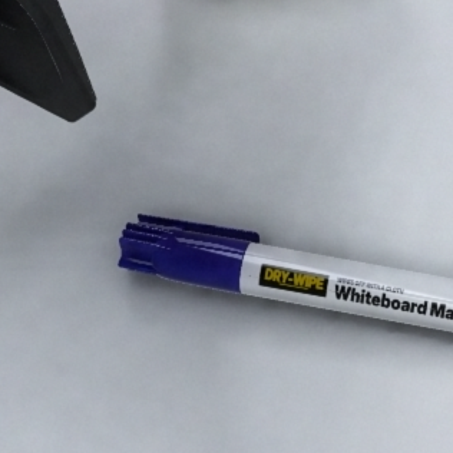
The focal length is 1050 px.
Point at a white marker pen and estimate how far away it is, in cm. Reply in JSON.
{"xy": [349, 280], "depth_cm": 29.4}
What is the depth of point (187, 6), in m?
0.401
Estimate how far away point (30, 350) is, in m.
0.298
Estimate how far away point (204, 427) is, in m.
0.281
